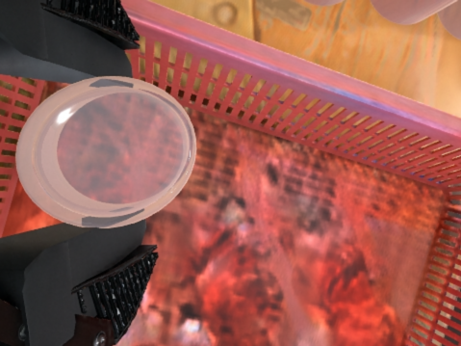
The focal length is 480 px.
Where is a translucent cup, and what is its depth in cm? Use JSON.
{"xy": [115, 177], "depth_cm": 15.1}
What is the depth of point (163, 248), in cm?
35.3
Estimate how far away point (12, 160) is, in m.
0.31
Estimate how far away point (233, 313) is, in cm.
37.2
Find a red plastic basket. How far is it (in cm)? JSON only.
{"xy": [280, 263], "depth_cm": 37.9}
